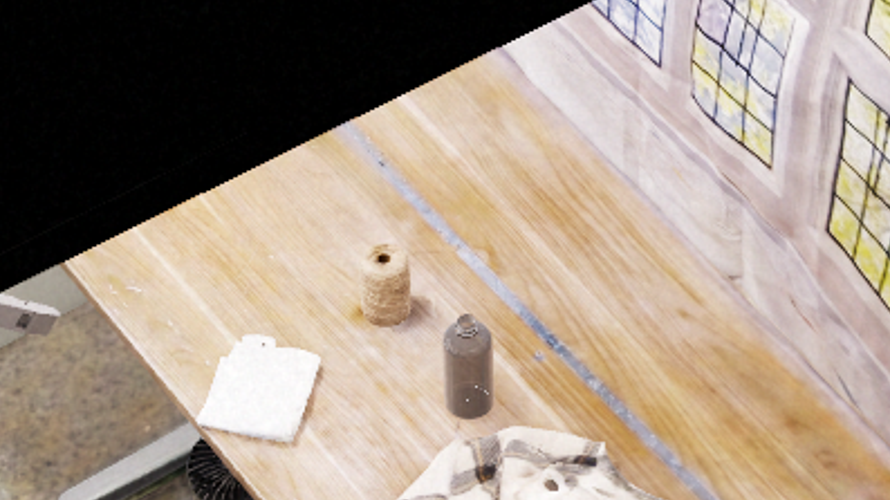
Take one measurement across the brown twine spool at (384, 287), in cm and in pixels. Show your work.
True size ≈ 12.0 cm
Edge pixels: (382, 242), (387, 327)
Size in the image = √((387 − 382)² + (327 − 242)²) = 85 px
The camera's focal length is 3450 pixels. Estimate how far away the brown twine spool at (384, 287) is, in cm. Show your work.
Depth = focal length × true size / size in the image = 3450 × 12.0 / 85 = 487.1 cm
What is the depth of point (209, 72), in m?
2.820
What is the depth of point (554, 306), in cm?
479.9
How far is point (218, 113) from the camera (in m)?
2.795
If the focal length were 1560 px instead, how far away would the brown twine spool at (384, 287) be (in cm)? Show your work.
Depth = focal length × true size / size in the image = 1560 × 12.0 / 85 = 220.2 cm
